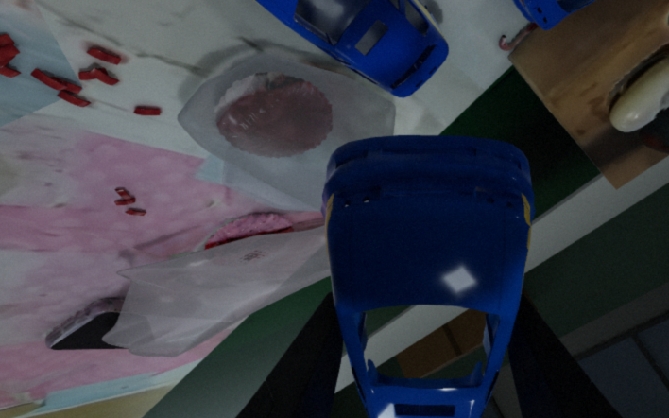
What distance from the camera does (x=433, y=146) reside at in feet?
0.279

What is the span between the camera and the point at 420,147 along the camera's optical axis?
0.086 meters

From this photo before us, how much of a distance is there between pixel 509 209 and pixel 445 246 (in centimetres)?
1.6

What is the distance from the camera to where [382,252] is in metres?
0.083

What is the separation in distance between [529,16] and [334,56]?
14.1 cm

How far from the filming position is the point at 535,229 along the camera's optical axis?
2.344 feet

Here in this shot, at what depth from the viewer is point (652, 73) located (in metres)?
0.247

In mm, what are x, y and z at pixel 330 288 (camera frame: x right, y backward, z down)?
(4, -586, 124)

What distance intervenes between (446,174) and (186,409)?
3.101ft

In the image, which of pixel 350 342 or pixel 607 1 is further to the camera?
pixel 607 1

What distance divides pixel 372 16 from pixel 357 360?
0.155 m

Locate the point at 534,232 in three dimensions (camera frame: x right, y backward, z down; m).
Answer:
(0.431, -0.729, 0.047)

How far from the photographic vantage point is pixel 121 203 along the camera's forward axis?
11.40 inches

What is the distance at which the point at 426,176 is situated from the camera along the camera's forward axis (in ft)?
0.265

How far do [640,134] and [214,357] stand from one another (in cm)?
67.4

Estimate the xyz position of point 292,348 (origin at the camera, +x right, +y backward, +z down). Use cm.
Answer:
(-0.9, -10.0, 3.7)

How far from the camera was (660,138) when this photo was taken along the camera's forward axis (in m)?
0.335

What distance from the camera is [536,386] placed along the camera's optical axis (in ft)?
0.276

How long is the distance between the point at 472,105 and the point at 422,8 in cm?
14.8
